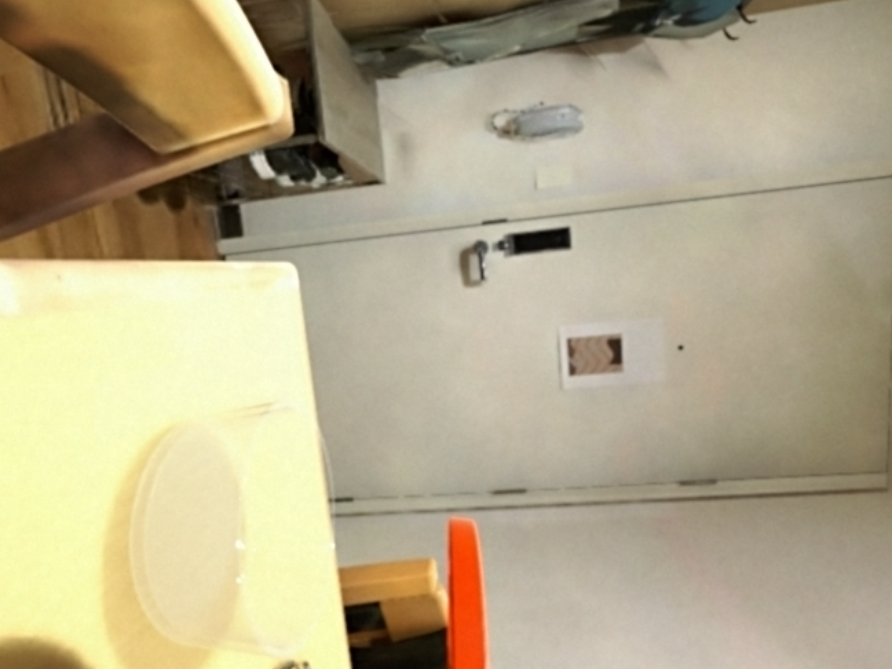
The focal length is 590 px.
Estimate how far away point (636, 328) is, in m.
1.909
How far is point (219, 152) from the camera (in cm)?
33.2
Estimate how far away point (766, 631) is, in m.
1.342
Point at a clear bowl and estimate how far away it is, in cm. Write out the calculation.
Pixel: (203, 516)
Edges: (231, 409), (231, 652)
Size in the image = 652 − 409 = 243 px
True size ≈ 13.1 cm
Depth = focal length × true size / size in the image = 590 × 13.1 / 243 = 31.8 cm
